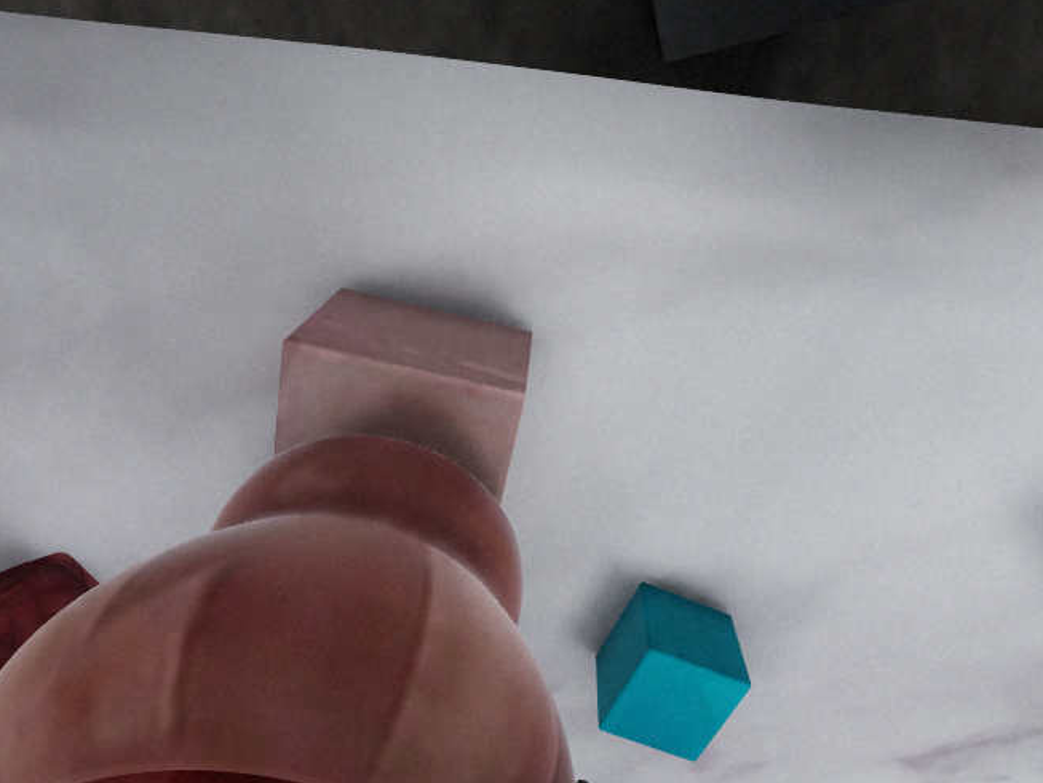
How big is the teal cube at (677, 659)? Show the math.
Actual size: about 5.5 cm
Endpoints: (645, 744), (699, 602)
Size in pixels = sqrt((699 - 645)^2 + (744 - 602)^2) = 152 px
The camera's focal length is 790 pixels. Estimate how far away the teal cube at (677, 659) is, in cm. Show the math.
Depth = focal length * actual size / size in pixels = 790 * 5.5 / 152 = 28.6 cm
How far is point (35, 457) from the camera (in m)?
0.269
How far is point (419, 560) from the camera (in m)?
0.130
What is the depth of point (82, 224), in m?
0.235
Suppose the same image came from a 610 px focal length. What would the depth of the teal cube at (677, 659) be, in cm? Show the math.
Depth = focal length * actual size / size in pixels = 610 * 5.5 / 152 = 22.1 cm
